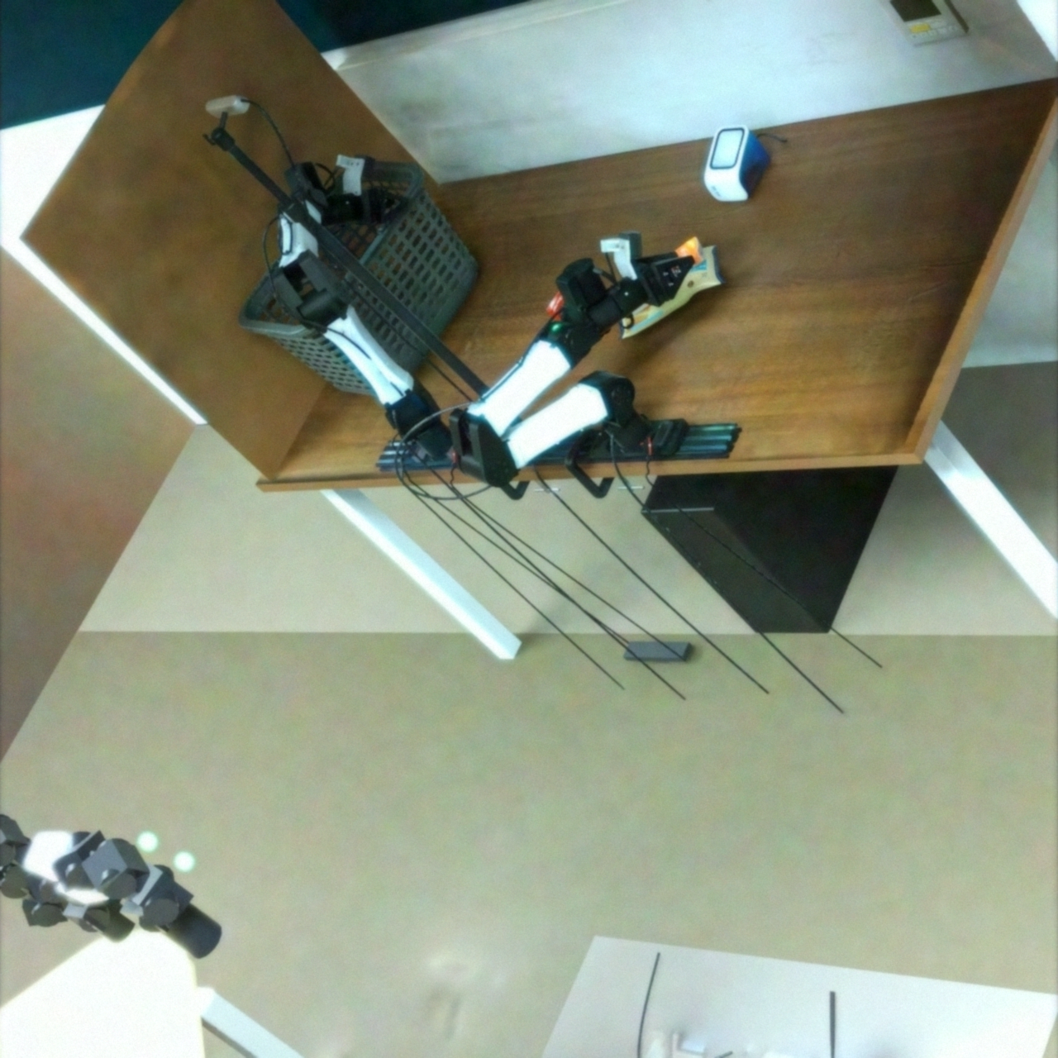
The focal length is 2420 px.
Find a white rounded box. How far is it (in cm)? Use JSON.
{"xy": [745, 153], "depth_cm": 447.2}
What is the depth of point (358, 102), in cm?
513.2
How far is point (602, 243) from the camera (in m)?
4.088
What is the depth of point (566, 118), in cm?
487.1
